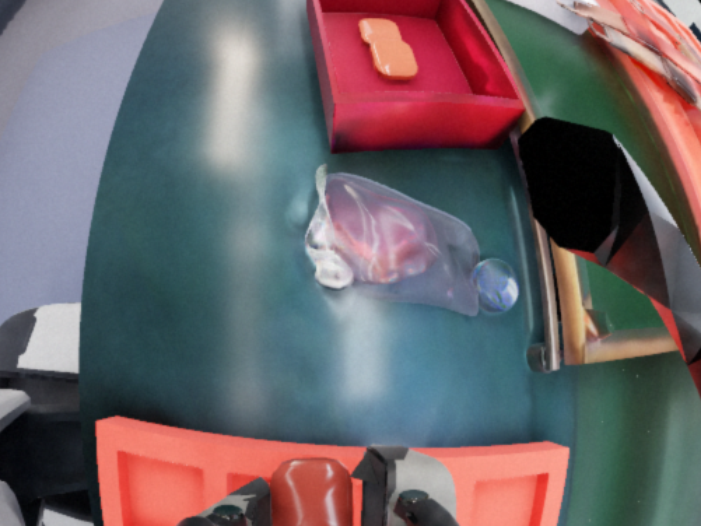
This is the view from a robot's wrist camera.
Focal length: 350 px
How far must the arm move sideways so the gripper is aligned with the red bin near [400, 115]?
Right: 5.0 cm
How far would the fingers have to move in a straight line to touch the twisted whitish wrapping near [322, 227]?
13.8 cm
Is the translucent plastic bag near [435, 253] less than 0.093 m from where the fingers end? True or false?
False
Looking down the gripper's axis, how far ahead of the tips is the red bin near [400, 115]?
1.5 cm
